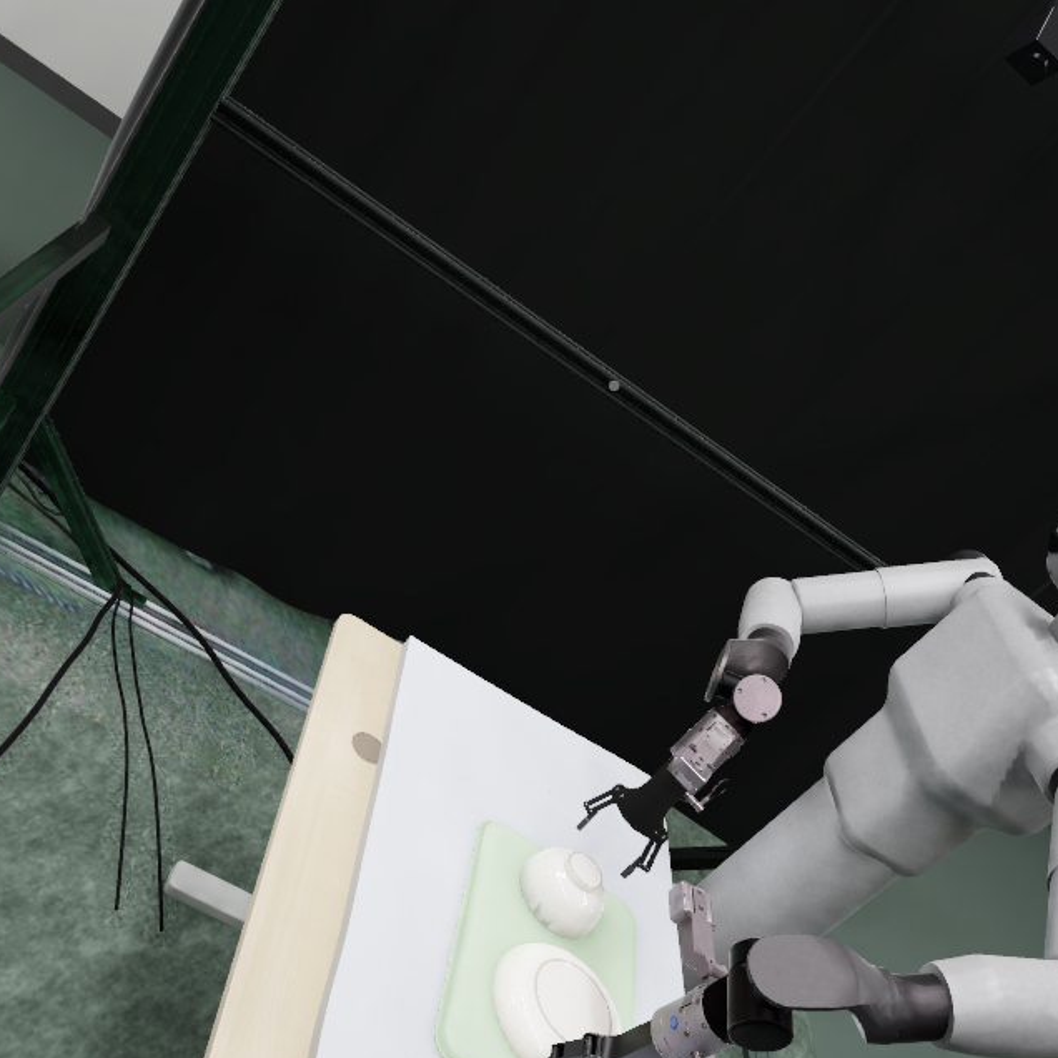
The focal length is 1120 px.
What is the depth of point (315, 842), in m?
1.279
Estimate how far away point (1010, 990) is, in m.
1.005
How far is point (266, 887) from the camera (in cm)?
119.0
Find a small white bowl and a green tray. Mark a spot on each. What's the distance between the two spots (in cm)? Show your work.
Small white bowl: pixel (566, 875), depth ≈ 136.8 cm
Green tray: pixel (491, 905), depth ≈ 133.2 cm
Offset in the image plane ≈ 9.4 cm
Depth offset = 136.8 - 133.2 = 3.6 cm
Straight-line distance = √(offset in the image plane² + depth offset²) = √(9.4² + 3.6²) = 10.1 cm
